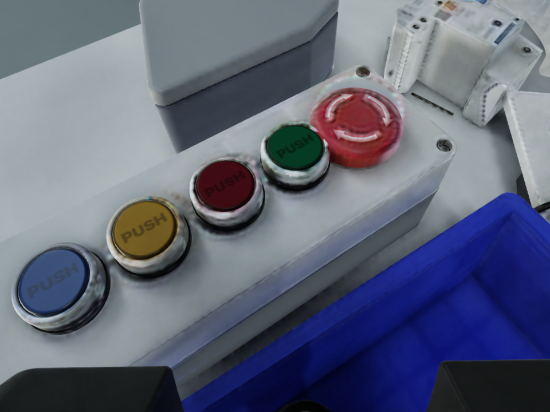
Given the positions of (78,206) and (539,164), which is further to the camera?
(539,164)

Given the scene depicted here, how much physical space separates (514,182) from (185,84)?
20.2 centimetres

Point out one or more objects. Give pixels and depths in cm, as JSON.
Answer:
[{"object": "button box", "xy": [124, 249], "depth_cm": 15.3}]

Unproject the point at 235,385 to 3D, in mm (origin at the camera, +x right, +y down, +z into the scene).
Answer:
(-14, 66, 155)

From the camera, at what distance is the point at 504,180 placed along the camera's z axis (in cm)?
25.1

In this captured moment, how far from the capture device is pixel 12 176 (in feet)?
0.892

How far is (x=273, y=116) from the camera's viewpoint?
0.196 meters

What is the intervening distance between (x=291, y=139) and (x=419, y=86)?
16.4 cm

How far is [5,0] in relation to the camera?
5.186ft

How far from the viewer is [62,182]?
0.268 metres

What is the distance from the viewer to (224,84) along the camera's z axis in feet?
0.783

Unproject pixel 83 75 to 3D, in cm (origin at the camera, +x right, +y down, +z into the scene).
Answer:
(-13.7, -9.4, 31.5)

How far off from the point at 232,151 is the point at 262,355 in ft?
0.282

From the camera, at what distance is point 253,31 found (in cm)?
24.0

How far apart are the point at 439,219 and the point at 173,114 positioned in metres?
0.162

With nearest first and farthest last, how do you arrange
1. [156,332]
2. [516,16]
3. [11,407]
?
1. [11,407]
2. [156,332]
3. [516,16]

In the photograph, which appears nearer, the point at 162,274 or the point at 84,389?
the point at 84,389

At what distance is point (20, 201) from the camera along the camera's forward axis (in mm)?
262
